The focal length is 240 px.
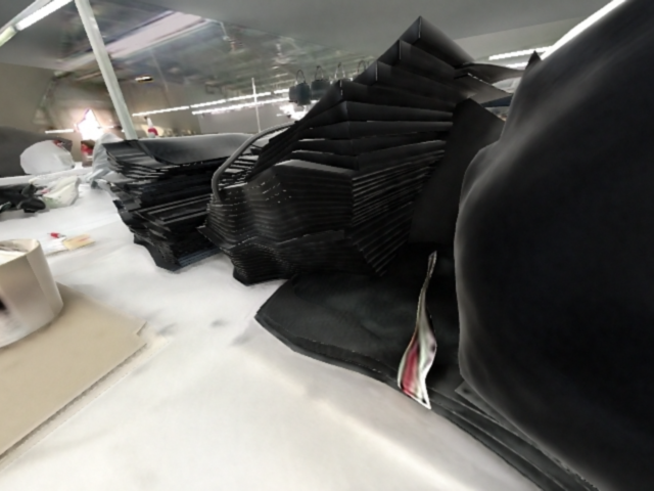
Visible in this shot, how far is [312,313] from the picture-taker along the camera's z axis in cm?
25.8

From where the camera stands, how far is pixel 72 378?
0.190m

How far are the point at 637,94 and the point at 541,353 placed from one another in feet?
0.281

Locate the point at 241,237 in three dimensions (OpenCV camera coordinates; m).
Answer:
(-0.110, -0.009, 0.291)

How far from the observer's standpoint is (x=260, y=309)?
10.94 inches

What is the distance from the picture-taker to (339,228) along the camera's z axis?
19.7cm

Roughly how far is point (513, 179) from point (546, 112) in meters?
0.035

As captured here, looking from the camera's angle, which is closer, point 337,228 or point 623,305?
point 623,305

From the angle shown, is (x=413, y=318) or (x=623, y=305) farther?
(x=413, y=318)

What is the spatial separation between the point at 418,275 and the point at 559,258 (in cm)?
18.7

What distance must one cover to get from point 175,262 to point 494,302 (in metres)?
0.392

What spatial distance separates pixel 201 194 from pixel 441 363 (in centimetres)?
38.3

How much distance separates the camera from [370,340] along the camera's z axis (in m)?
0.225

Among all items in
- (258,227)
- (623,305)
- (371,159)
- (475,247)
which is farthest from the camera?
(258,227)

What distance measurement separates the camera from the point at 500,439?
0.524ft

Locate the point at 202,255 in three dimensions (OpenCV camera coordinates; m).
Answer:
(-0.209, 0.016, 0.376)

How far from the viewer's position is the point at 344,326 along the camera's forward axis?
23.7 cm

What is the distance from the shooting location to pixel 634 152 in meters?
0.073

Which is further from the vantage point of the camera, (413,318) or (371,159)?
(413,318)

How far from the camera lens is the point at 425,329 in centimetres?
17.7

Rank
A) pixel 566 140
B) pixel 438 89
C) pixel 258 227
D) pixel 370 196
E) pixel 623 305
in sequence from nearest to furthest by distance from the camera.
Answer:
pixel 623 305
pixel 566 140
pixel 370 196
pixel 438 89
pixel 258 227

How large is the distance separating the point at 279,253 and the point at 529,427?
0.224m

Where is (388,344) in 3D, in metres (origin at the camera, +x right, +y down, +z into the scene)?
(0.053, 0.089, 0.222)
